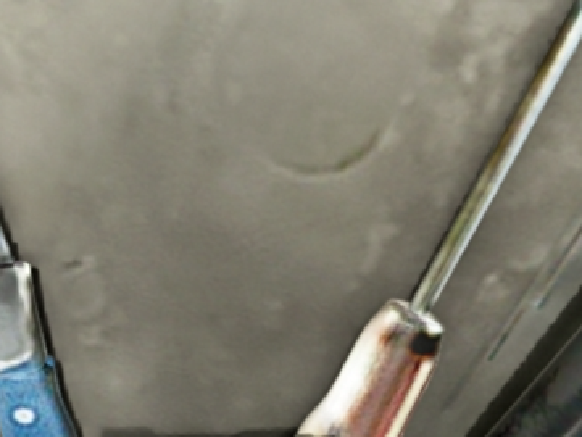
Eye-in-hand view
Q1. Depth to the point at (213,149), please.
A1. Along the camera's viewing axis, the point at (213,149) is 195 mm out.

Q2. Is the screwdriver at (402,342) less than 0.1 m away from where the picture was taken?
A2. No.

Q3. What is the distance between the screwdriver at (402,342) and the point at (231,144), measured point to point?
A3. The vector from the screwdriver at (402,342) to the point at (231,144) has a length of 87 mm.

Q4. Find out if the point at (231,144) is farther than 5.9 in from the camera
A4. Yes.

